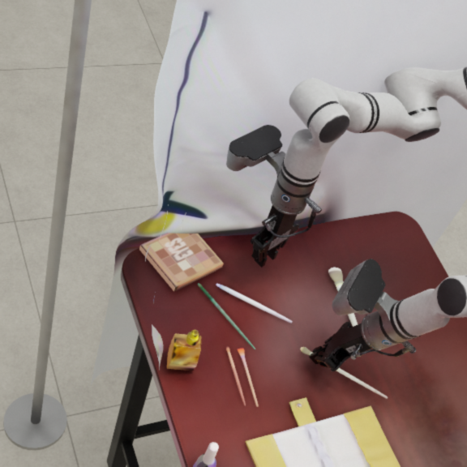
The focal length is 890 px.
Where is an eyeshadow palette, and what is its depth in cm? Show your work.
Location: (173, 253)
Edges: (163, 234), (200, 278)
Size in the image = √((200 - 163)² + (278 - 234)²) = 57 px
Physical size ≈ 10.5 cm
Distance from the camera = focal length × physical size / size in the image = 890 × 10.5 / 57 = 163.9 cm
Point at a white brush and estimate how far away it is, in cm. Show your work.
Location: (270, 310)
Edges: (216, 284), (291, 322)
Size in the image = √((291 - 216)² + (322 - 284)²) = 84 px
Physical size ≈ 14.4 cm
Distance from the camera = focal length × physical size / size in the image = 890 × 14.4 / 84 = 152.6 cm
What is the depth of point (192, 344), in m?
1.361
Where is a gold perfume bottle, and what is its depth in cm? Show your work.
Location: (188, 354)
Edges: (168, 350), (200, 353)
Size in the image = √((200 - 168)² + (353 - 350)²) = 32 px
Physical size ≈ 5.1 cm
Distance from the camera = focal length × physical size / size in the image = 890 × 5.1 / 32 = 141.8 cm
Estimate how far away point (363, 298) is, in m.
1.267
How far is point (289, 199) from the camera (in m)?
1.348
